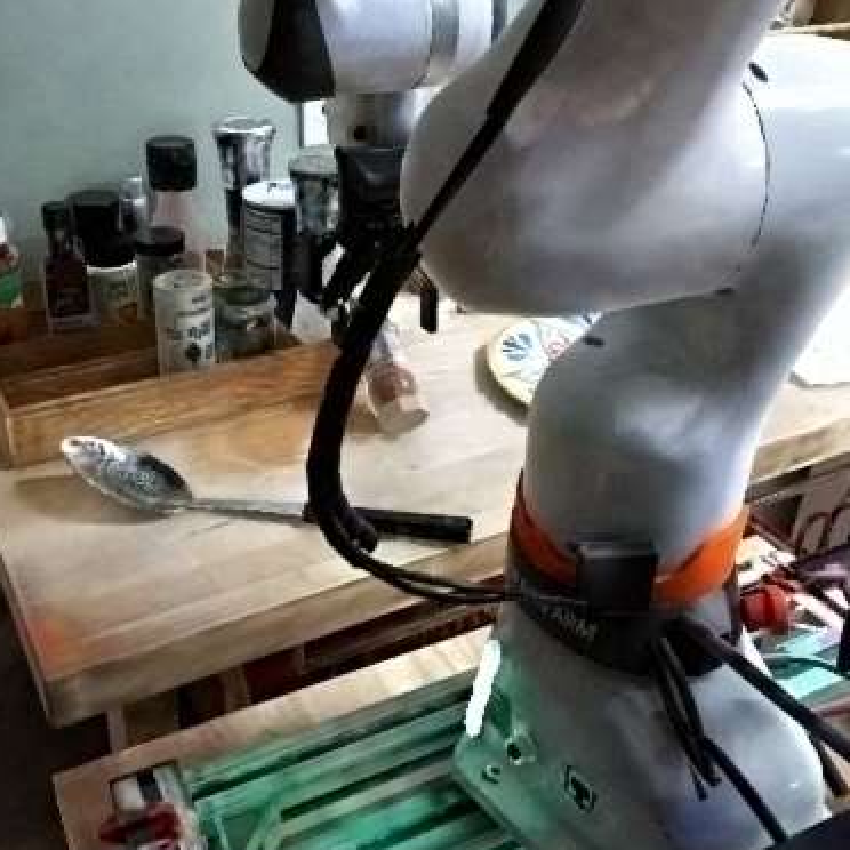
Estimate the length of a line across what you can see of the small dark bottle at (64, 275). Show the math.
Actual size ≈ 9.5 cm
Edge pixels: (59, 230), (71, 331)
Size in the image = √((71 − 59)² + (331 − 230)²) = 102 px
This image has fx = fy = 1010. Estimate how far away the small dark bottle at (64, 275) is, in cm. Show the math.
Distance from the camera = focal length × actual size / size in the image = 1010 × 9.5 / 102 = 94.1 cm
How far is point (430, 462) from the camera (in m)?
0.84
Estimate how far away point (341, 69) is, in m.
0.66
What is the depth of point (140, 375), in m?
0.91
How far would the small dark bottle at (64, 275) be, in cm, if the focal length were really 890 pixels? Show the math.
Distance from the camera = focal length × actual size / size in the image = 890 × 9.5 / 102 = 82.9 cm
